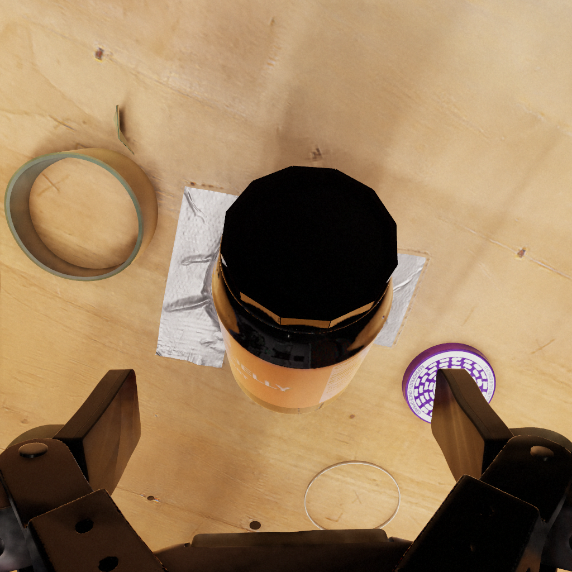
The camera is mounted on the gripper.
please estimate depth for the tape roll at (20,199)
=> It's roughly 0.308 m from the lens.
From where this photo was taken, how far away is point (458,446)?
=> Estimated at 0.123 m.
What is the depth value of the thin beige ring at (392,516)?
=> That's 0.418 m.
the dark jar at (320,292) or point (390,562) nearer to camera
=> The closer one is point (390,562).
